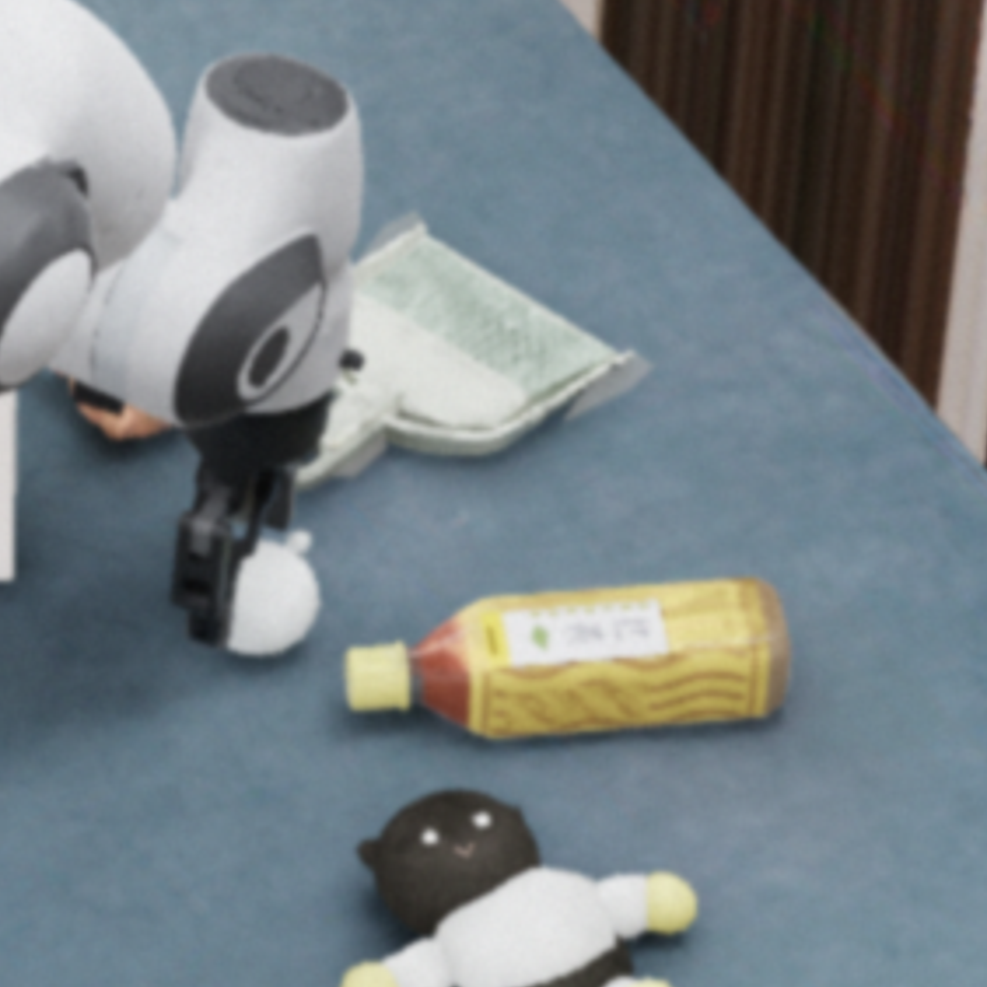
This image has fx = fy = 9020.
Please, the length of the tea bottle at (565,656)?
0.19 metres or so.
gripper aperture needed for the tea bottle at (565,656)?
roughly 0.07 metres
